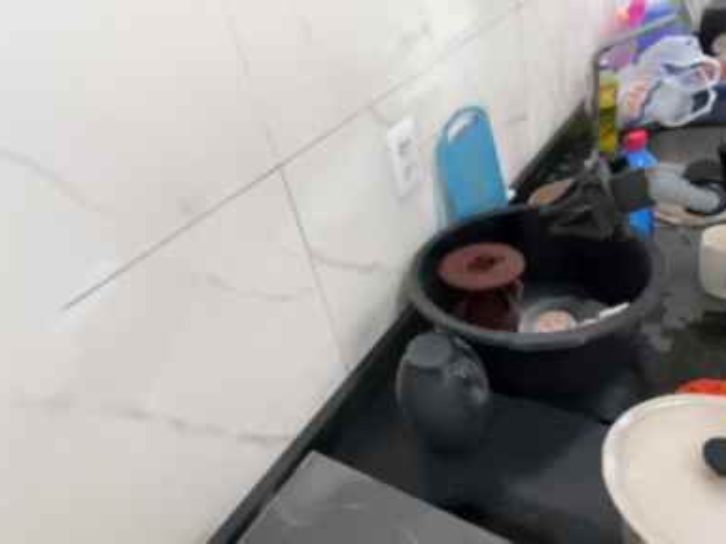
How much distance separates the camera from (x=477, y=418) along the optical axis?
2.301 ft

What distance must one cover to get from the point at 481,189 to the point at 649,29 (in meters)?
0.52

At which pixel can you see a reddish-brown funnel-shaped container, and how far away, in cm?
(490, 297), 84.7 cm

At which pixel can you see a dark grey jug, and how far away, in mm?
[443,399], 667 mm

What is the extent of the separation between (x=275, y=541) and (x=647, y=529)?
1.330 feet

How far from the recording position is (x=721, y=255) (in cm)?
84.1

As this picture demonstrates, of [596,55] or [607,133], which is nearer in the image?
[596,55]

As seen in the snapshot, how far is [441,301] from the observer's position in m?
0.97

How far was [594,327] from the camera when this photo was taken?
0.68 meters

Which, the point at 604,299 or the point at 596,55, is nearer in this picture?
the point at 604,299

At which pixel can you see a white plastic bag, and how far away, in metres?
[666,102], 1.438 metres

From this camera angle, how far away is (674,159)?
60.40 inches

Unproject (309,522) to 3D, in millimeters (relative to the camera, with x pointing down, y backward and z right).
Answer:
(302, -639, -64)

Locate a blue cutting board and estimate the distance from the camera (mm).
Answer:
[473, 153], 1027 mm

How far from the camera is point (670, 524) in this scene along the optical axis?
1.386ft

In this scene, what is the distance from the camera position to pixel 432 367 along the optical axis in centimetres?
65.8

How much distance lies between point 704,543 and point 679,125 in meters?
1.34

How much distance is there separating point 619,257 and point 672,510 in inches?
21.32

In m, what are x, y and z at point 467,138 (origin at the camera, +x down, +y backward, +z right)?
(-0.253, -1.009, 0.201)

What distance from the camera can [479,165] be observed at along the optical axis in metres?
1.04

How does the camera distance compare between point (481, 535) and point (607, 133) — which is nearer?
point (481, 535)
